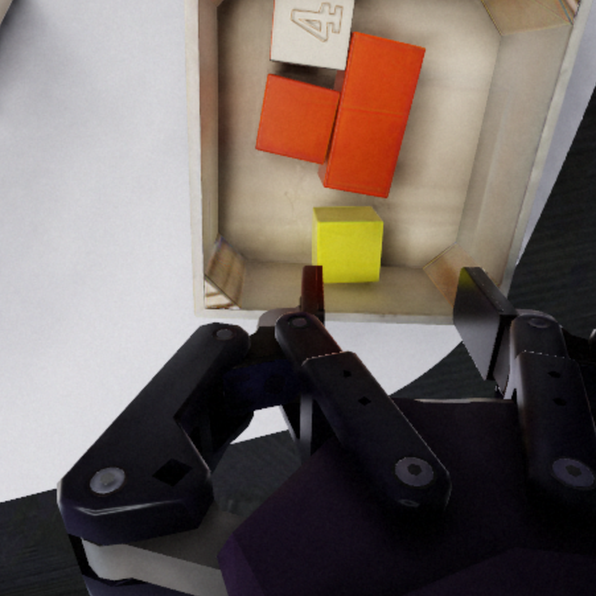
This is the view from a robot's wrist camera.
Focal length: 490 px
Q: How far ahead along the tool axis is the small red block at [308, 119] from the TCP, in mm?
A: 54mm
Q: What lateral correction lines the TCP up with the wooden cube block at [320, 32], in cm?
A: left by 2.3cm
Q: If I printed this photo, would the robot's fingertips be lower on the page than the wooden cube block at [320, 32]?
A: yes
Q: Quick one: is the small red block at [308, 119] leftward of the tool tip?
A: yes
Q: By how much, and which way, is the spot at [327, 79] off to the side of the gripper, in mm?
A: left by 19mm
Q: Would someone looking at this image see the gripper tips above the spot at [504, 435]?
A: yes
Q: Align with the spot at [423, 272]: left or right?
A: right
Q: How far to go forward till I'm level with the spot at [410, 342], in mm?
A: 85mm
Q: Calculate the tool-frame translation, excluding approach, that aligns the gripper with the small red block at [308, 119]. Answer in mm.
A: left by 27mm, up by 48mm
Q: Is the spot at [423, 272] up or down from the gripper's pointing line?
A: down
